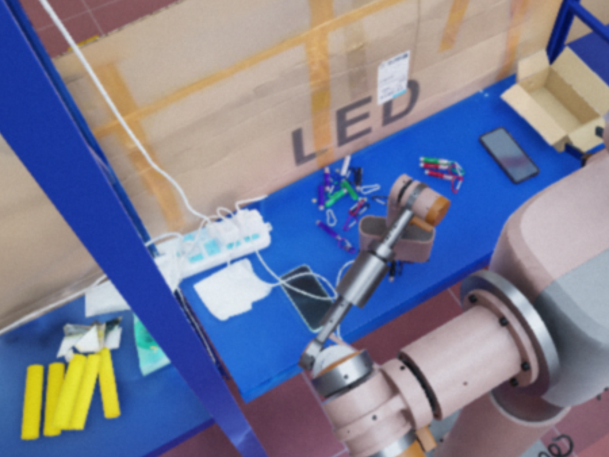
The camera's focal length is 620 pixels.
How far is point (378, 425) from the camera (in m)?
0.676
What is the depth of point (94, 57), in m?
0.945
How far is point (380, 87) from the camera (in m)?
1.371
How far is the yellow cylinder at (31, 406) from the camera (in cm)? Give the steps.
Physical size ≈ 14.5 cm
Edges: (29, 439), (35, 365)
Size in pixels = √((35 - 29)² + (439 - 365)²) = 74 px
Distance from the camera = focal length · physical size / size in pixels = 620 · 14.5 / 74 = 121.5 cm
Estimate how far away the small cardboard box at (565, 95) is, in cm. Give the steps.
Physical size ≈ 20.4 cm
Edges: (533, 128), (591, 70)
Size in pixels = √((591 - 533)² + (128 - 70)²) = 82 px
Distance from the camera = focal length · physical size / size in pixels = 620 · 20.4 / 82 = 154.2 cm
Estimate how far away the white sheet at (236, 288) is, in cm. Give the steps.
Physical size ≈ 12.4 cm
Edges: (206, 305), (257, 277)
Size in pixels = √((257 - 206)² + (305 - 277)²) = 58 px
Distance from the camera = focal length · physical size / size in pixels = 620 · 12.4 / 58 = 132.6 cm
